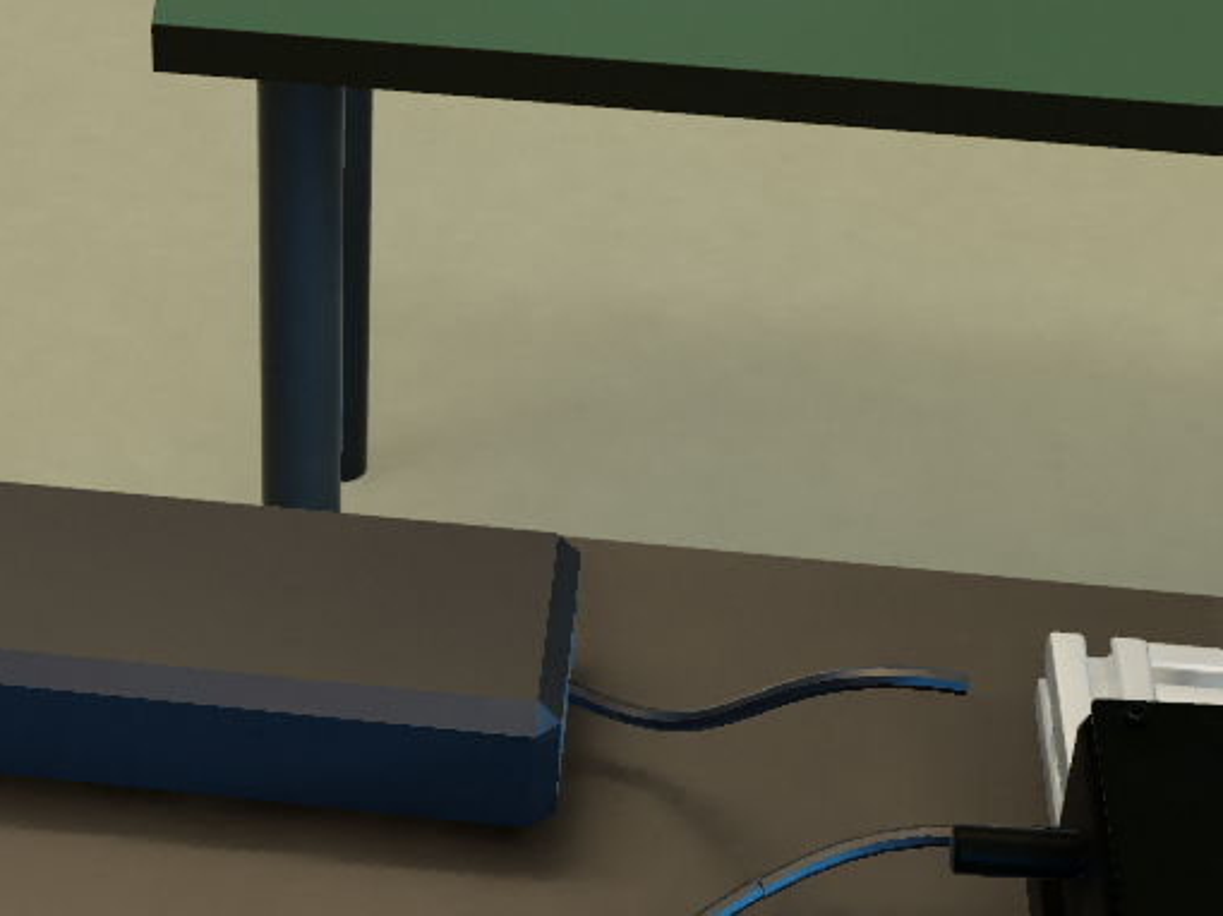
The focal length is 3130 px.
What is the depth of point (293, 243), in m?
1.150
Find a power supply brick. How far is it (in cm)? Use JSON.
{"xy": [73, 603], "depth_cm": 63.8}
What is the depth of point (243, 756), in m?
0.628
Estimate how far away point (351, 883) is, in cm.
62.4
